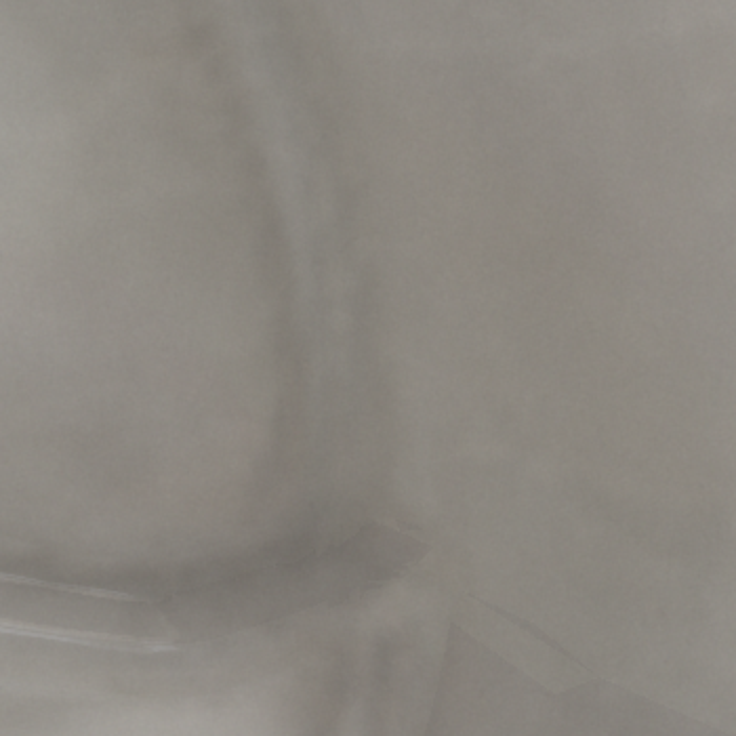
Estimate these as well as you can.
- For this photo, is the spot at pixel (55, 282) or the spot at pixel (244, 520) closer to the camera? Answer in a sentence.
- Pretty sure it's the spot at pixel (55, 282).
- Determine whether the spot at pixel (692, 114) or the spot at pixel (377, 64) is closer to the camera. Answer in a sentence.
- It's the spot at pixel (692, 114).
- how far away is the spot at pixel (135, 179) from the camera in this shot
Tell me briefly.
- About 12.1 cm from the camera.
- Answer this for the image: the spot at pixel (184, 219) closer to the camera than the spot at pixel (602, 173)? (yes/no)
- no
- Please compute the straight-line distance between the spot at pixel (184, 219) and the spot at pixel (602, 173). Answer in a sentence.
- I'd say 5.1 cm.
